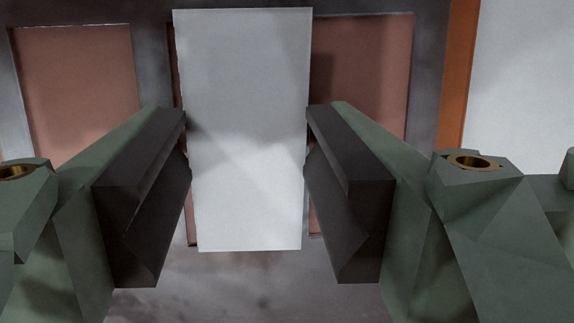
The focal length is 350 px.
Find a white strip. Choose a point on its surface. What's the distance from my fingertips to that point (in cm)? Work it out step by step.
Where the fingertips would meet: pixel (246, 141), depth ≈ 10.4 cm
White strip: pixel (263, 144), depth ≈ 10.2 cm
Ahead = object depth - fingertip depth = 10.2 - 10.4 = -0.2 cm
Right of the fingertips ≈ 0.5 cm
Down from the fingertips ≈ 0.1 cm
Straight-line distance = sqrt(ahead^2 + right^2 + down^2) = sqrt((-0.2)^2 + 0.5^2 + 0.1^2) = 0.5 cm
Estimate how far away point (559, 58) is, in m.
0.138
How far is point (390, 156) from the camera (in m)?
0.061
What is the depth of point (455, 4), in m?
0.115
